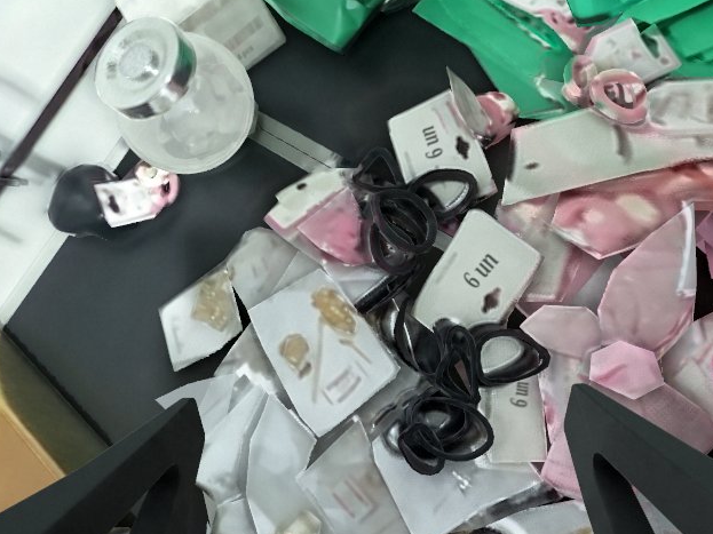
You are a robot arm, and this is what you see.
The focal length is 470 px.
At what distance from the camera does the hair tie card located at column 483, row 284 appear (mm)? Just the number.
234
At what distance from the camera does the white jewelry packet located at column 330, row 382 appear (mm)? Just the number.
243
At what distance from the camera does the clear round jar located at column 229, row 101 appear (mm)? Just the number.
291
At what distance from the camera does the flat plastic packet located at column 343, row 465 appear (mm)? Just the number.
231
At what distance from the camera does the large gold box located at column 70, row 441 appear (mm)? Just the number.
291
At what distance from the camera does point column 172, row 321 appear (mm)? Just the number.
316
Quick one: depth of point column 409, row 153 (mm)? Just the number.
273
